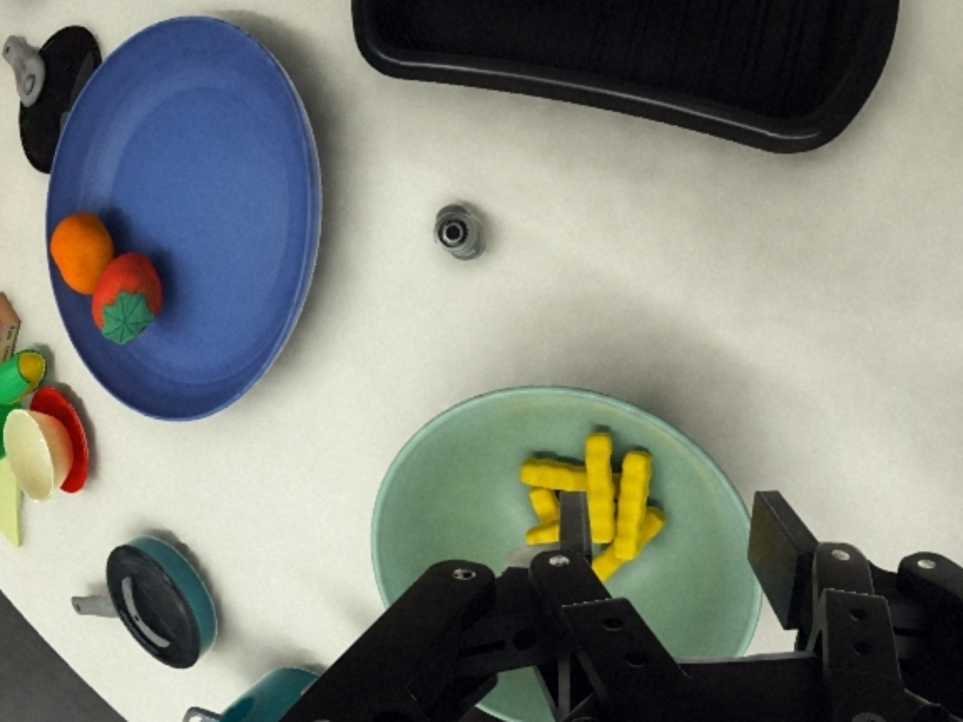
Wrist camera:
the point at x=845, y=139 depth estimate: 0.248 m
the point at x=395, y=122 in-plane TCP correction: 0.120 m left, 0.135 m up
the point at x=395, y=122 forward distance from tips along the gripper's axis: 0.174 m
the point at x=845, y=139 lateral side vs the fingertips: Right
